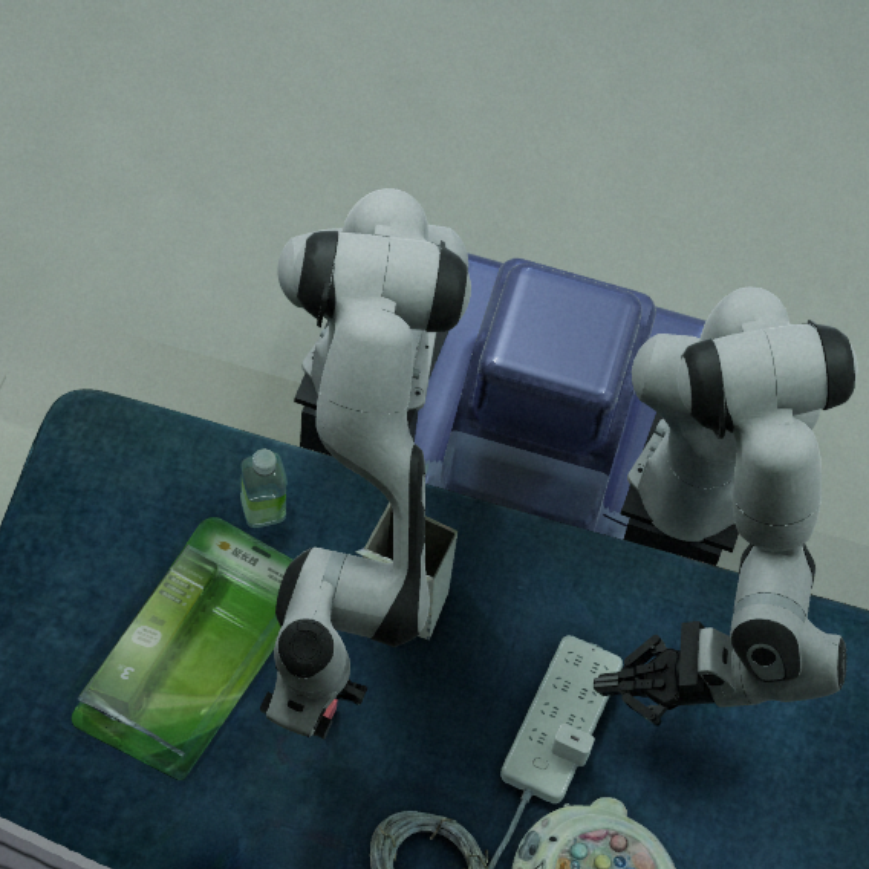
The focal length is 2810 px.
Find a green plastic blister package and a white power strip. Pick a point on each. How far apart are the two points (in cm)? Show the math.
Green plastic blister package: pixel (218, 649), depth ≈ 385.4 cm
White power strip: pixel (556, 704), depth ≈ 387.4 cm
Offset across the image ≈ 47.0 cm
Depth offset = 387.4 − 385.4 = 2.0 cm
Total distance = √(offset across the image² + depth offset²) = √(47.0² + 2.0²) = 47.0 cm
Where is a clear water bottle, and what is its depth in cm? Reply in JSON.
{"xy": [256, 487], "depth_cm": 387.6}
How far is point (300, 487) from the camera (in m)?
4.023
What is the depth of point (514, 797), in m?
3.837
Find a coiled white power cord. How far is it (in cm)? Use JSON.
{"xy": [392, 843], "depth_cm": 377.8}
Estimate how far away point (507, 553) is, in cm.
400.4
